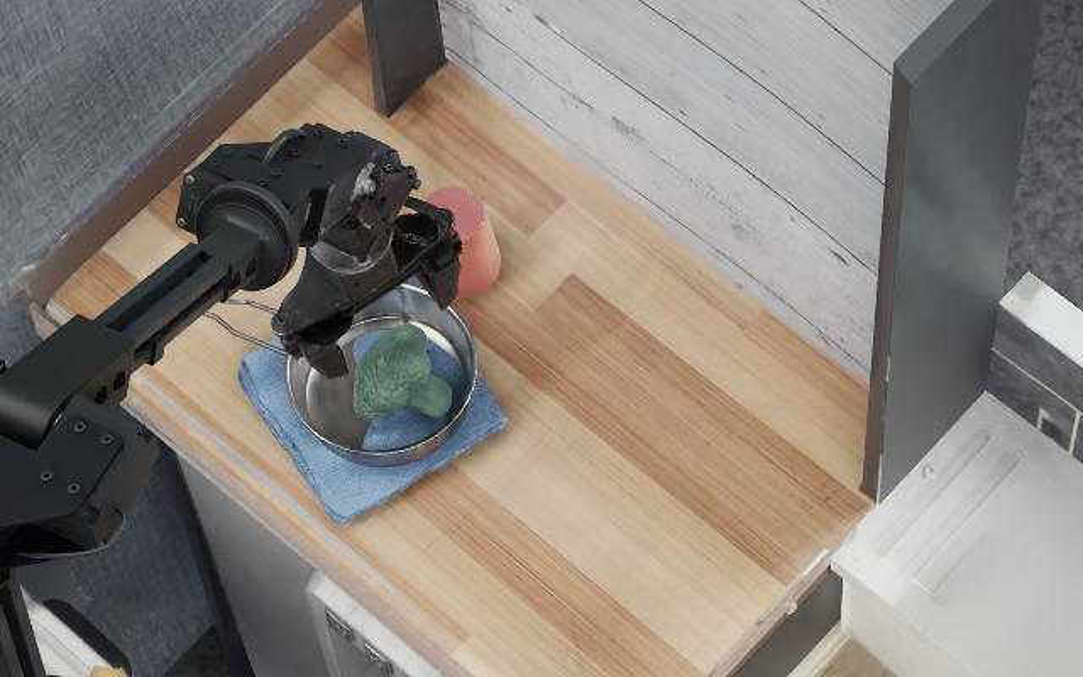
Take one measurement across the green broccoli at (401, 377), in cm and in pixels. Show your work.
True size ~ 4.1 cm
Endpoints: (400, 325), (402, 407)
Apparent size = sqrt((402 - 400)**2 + (407 - 325)**2) = 82 px
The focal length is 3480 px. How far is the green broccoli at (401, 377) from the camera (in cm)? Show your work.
Depth = focal length * true size / apparent size = 3480 * 4.1 / 82 = 174.0 cm
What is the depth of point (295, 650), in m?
2.06
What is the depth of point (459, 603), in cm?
172.1
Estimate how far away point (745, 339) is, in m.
1.78
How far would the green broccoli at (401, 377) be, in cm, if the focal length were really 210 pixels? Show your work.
Depth = focal length * true size / apparent size = 210 * 4.1 / 82 = 10.5 cm
